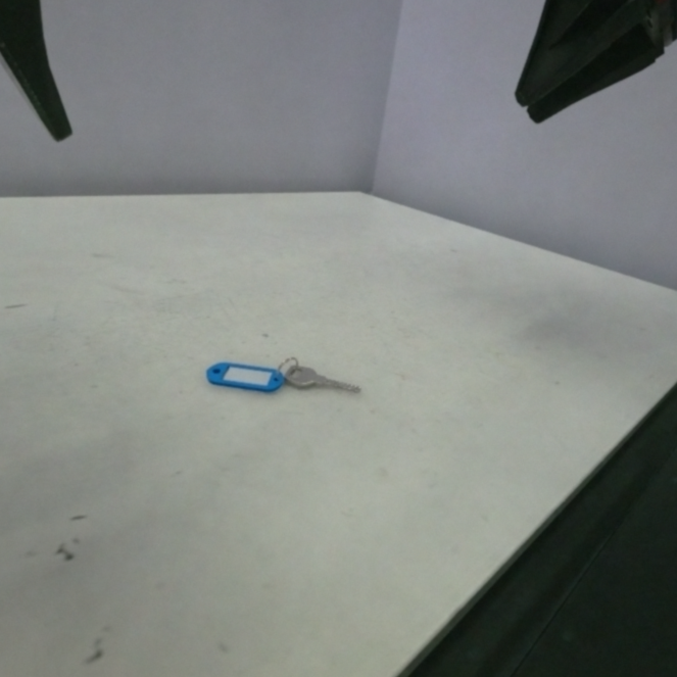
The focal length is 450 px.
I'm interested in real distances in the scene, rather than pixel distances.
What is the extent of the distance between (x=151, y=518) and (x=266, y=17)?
81.2 cm

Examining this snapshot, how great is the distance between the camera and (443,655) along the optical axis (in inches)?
6.71

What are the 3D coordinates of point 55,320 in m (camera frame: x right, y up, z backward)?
(-0.204, 0.013, -0.329)

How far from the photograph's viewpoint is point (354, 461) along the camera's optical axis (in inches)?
9.39

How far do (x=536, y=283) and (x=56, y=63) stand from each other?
0.677 m

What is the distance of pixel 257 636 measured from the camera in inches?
6.10

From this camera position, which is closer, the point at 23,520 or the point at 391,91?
the point at 23,520

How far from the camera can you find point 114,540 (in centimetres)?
18.0

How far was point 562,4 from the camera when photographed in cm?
29.6

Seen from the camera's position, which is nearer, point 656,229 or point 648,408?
point 648,408

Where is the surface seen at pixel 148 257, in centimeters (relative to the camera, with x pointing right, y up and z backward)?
(-19.4, 8.3, -46.7)

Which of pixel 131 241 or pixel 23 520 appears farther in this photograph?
pixel 131 241

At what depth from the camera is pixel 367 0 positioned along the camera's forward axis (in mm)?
848

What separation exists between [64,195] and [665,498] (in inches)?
30.14

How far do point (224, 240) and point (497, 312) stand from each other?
0.328 meters

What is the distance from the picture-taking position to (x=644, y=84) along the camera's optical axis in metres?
0.652

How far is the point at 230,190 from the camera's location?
82.8 cm
